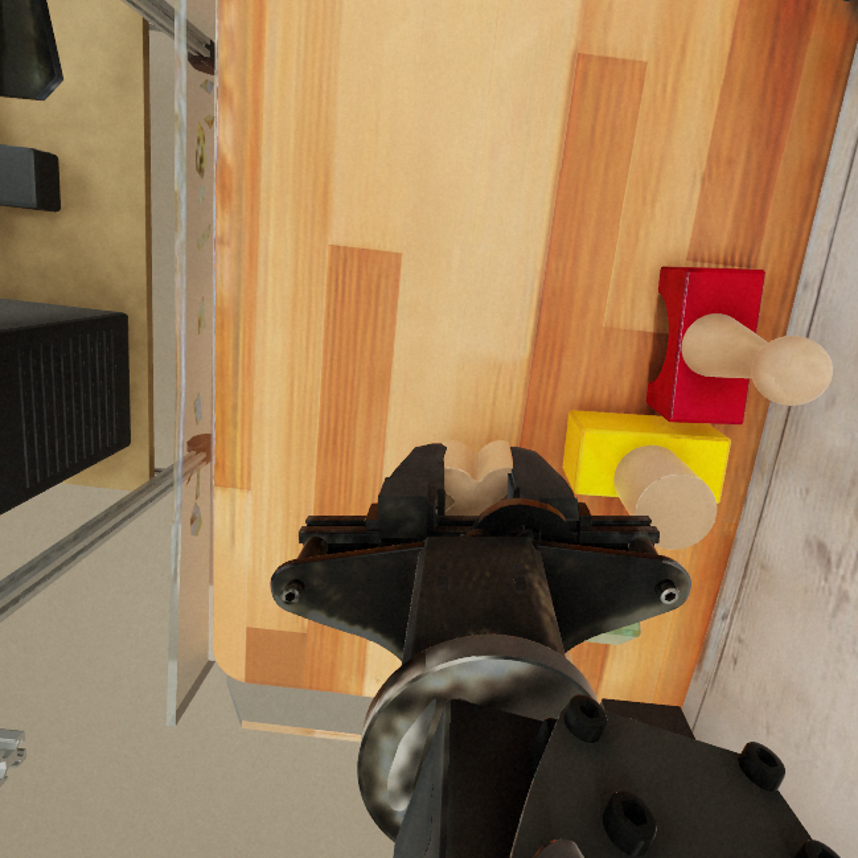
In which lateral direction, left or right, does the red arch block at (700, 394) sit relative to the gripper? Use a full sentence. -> In the photo, the red arch block at (700, 394) is found to the right of the gripper.
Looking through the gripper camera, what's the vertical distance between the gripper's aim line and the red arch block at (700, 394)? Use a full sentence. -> Aligning the fingers with the red arch block at (700, 394), as seen in the wrist camera, takes a vertical move of 2.5 centimetres up.
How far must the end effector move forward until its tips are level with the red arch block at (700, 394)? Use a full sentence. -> The remaining forward travel before the fingers are even with the red arch block at (700, 394) is 2.0 centimetres.
